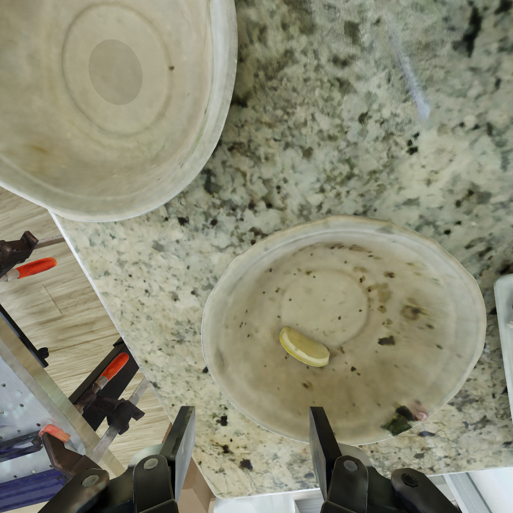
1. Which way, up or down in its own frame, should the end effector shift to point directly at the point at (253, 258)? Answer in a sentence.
For pointing at the point at (253, 258), the required vertical shift in the gripper's own frame is up.
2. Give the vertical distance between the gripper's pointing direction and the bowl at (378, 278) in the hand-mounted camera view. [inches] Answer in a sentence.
Move 2.7 inches up.
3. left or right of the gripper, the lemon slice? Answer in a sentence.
That's right.
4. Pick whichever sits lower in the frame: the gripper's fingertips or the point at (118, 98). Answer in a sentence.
In the frame, the gripper's fingertips appear lower than the point at (118, 98).
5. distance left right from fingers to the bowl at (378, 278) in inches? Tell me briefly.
About 4.4 inches to the right, I think.
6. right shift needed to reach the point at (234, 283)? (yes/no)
No
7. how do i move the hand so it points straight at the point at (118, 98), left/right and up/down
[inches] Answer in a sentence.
That's 4.2 inches to the left and 8.4 inches up.
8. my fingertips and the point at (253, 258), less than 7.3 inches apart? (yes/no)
Yes
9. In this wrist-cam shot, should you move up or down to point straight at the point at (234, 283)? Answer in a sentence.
That's a move up.
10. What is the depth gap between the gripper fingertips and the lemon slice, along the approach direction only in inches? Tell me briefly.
Still 4.2 inches.
